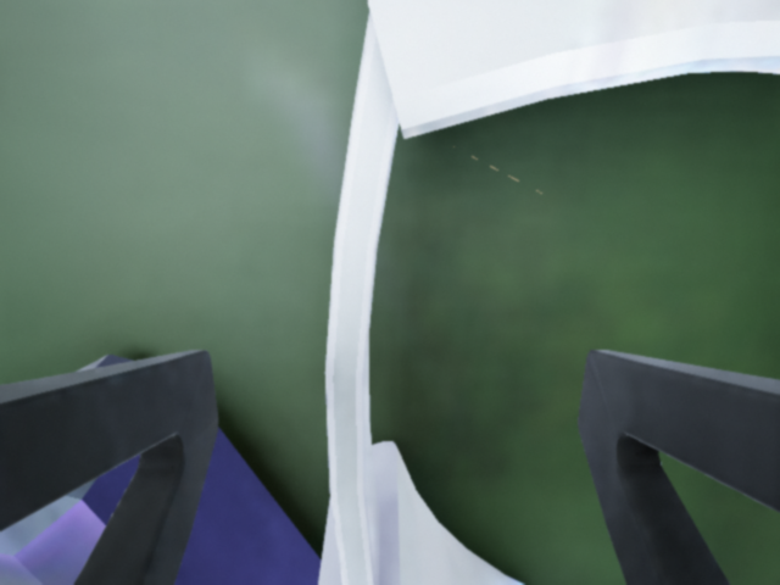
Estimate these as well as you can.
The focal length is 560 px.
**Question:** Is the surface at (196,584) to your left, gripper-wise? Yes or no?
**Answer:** Yes.

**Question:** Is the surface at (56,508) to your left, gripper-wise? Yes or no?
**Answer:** Yes.

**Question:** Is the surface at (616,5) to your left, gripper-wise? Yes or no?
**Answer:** No.

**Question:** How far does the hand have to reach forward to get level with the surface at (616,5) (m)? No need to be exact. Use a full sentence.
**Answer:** The approach-axis offset between the TCP and the surface at (616,5) is 0.01 metres.

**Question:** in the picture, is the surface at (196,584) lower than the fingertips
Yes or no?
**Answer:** Yes.

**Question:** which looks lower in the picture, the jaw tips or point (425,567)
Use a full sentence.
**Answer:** Point (425,567) is lower in the picture.

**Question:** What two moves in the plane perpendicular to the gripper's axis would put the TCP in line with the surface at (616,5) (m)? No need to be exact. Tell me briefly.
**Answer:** It's 0.03 metres right and 0.06 metres up.

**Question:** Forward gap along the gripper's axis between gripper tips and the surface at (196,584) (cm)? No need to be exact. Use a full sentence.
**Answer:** Ignoring sideways offset, the surface at (196,584) is ahead of the fingertips along the gripper's pointing direction by 2 centimetres.

